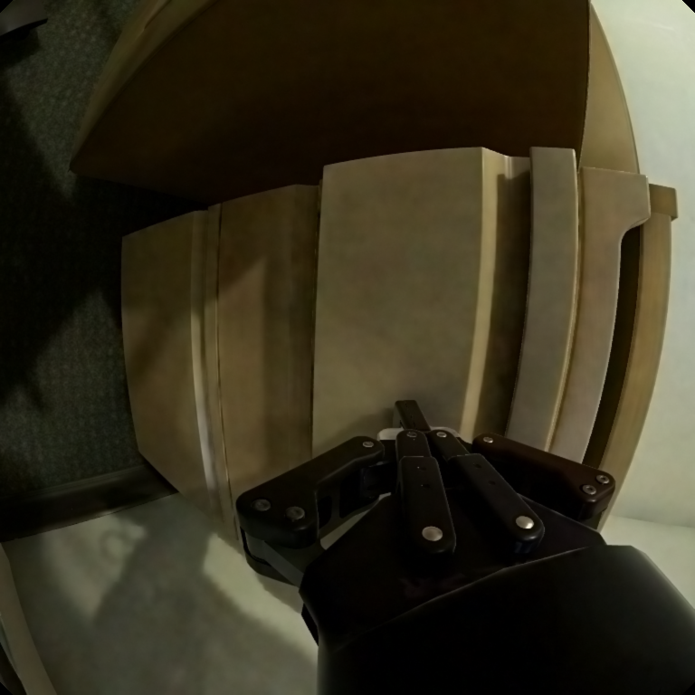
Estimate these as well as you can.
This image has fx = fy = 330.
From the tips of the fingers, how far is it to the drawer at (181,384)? 295 mm
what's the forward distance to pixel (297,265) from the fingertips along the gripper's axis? 88 mm
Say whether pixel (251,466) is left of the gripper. yes
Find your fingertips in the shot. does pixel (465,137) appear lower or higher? higher
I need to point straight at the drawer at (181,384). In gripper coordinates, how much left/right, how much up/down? 224 mm to the left; 51 mm down
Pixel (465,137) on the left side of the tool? no
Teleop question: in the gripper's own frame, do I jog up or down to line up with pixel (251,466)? down
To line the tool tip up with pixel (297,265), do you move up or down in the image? up
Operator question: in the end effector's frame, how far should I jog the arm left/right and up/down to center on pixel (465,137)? 88 mm to the right; 214 mm up
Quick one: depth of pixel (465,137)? 268 mm
